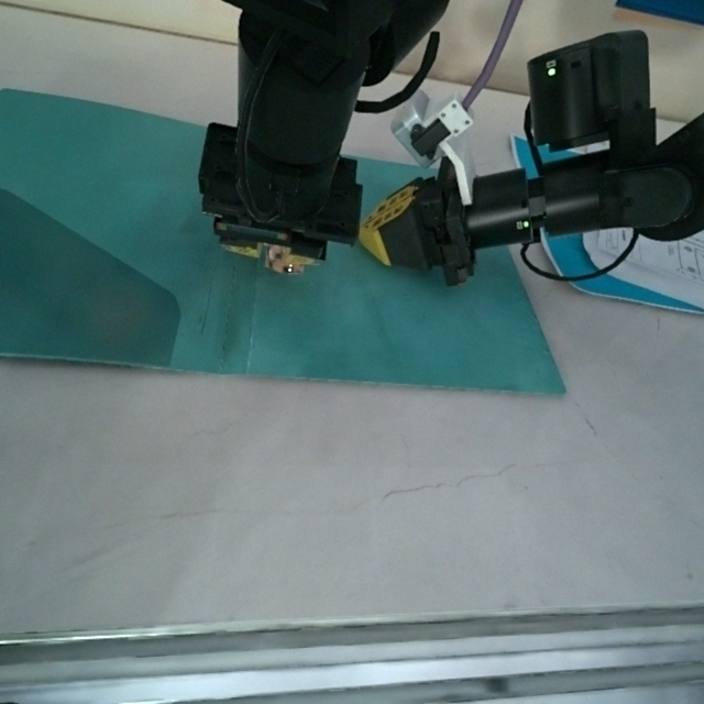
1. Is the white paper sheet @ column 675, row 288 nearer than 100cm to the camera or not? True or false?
true
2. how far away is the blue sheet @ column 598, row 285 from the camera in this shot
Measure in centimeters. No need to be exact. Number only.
47
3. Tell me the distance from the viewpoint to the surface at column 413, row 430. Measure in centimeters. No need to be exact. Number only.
33
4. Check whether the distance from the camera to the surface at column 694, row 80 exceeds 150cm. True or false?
false
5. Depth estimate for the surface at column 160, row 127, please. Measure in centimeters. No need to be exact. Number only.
48
